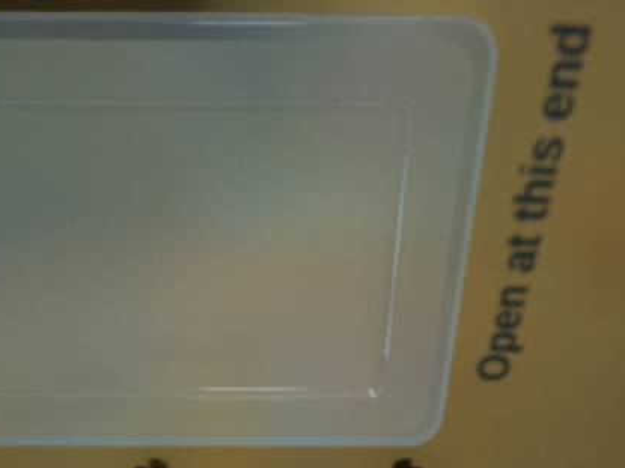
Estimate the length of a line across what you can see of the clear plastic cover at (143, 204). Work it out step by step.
Physical size ≈ 12.2 cm
Edges: (143, 12), (143, 448)
Apparent size = 448 - 12 = 436 px
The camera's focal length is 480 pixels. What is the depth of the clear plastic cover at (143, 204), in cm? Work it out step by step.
Depth = focal length · physical size / apparent size = 480 · 12.2 / 436 = 13.4 cm
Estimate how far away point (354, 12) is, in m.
0.115
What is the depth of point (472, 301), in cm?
14.1
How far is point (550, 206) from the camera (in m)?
0.131
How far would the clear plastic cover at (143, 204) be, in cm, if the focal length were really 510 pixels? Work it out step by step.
Depth = focal length · physical size / apparent size = 510 · 12.2 / 436 = 14.3 cm
